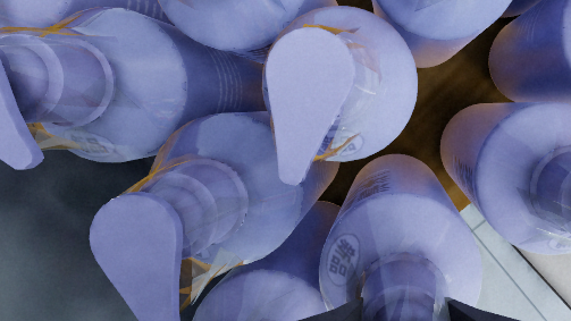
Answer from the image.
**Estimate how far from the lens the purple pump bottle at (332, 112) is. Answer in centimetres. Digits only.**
12.1

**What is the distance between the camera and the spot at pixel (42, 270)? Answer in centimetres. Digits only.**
21.7

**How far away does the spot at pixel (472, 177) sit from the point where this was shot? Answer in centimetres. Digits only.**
17.6

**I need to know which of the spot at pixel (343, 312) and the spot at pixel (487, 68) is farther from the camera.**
spot at pixel (487, 68)

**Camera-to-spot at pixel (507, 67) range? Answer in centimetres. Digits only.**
23.3

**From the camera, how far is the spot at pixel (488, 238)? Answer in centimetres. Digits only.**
87.7

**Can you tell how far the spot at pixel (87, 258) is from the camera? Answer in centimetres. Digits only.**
23.7

